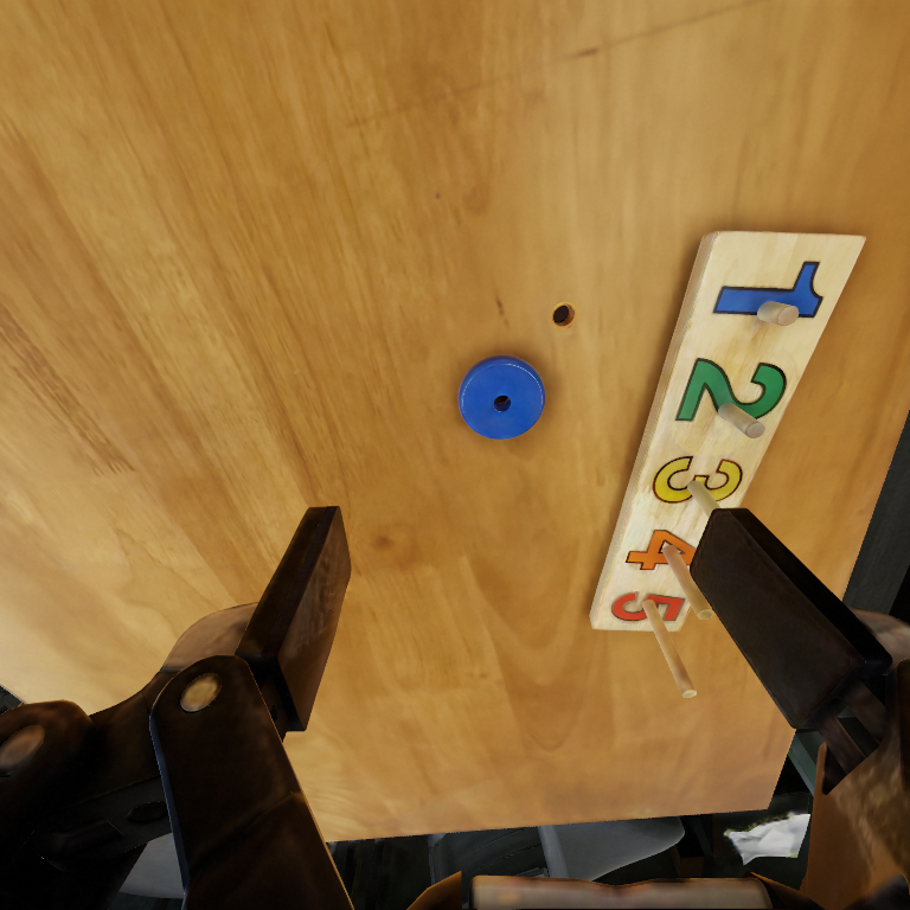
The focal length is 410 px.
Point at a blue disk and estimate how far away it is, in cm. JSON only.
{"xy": [531, 389], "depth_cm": 17.3}
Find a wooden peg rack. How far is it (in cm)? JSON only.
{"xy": [726, 403], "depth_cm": 17.3}
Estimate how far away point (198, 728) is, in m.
0.050
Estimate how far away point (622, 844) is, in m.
1.044
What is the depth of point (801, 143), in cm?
14.0
